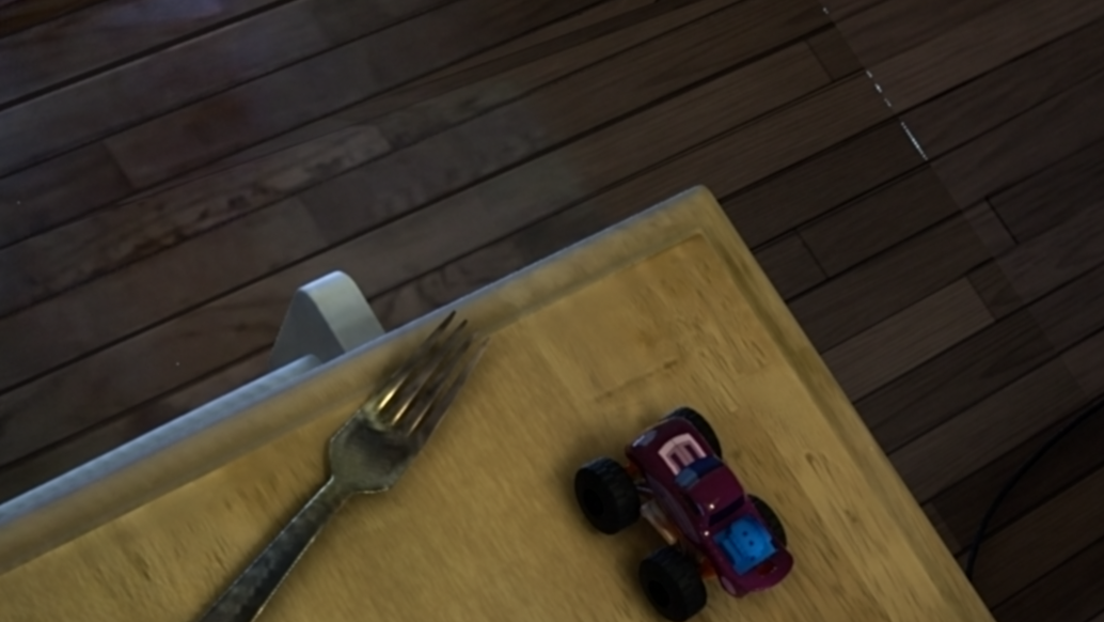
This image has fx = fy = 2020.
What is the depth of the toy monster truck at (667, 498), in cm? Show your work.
Physical size ≈ 6.9 cm
Edges: (627, 443), (741, 598)
Size in the image = sqrt((741 - 627)^2 + (598 - 443)^2) = 192 px
Depth = focal length * physical size / size in the image = 2020 * 6.9 / 192 = 72.6 cm
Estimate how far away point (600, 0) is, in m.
1.944
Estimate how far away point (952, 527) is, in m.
1.880
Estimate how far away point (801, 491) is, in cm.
78.2
